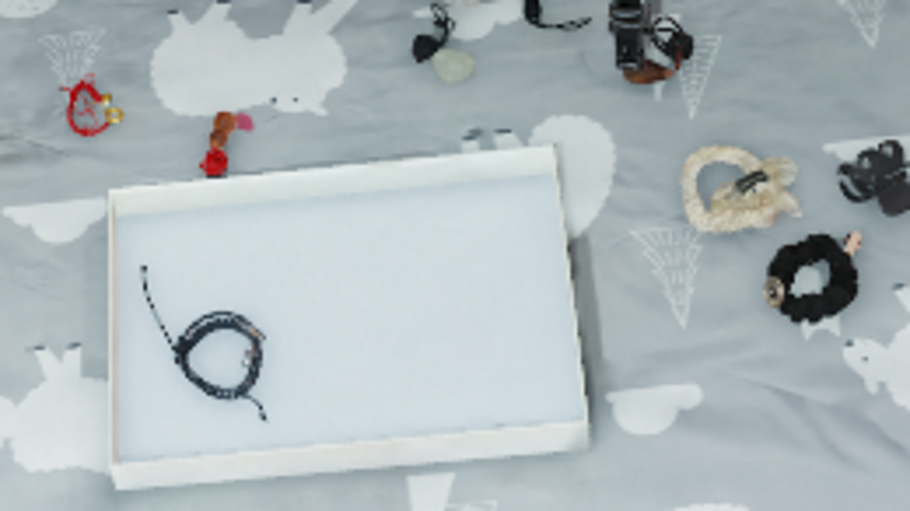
Tell me if the cream tray box would slide into a 2 feet opening without touching the sides.
1: No 2: Yes
2
From where this photo was taken, how far away is the cream tray box?
1: 7.4 feet 2: 14.4 feet
1
